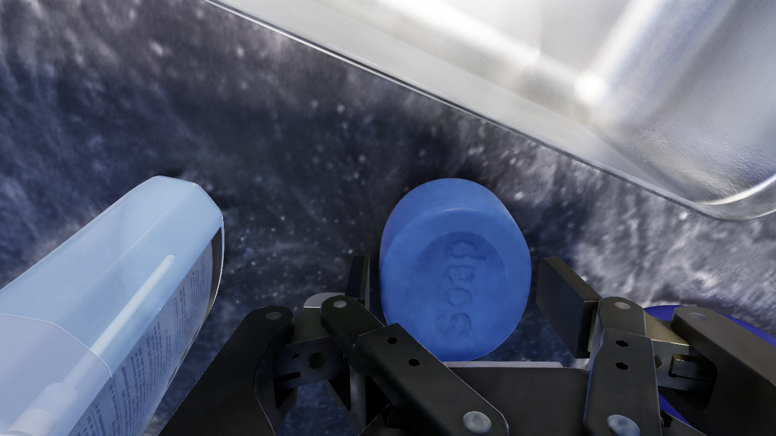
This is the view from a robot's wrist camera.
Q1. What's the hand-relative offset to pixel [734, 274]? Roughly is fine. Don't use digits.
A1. right: five inches, down: zero inches, forward: zero inches

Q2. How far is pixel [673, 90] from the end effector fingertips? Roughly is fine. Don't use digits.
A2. seven inches

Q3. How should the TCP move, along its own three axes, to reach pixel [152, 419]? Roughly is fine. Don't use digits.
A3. left: six inches, down: four inches, forward: one inch

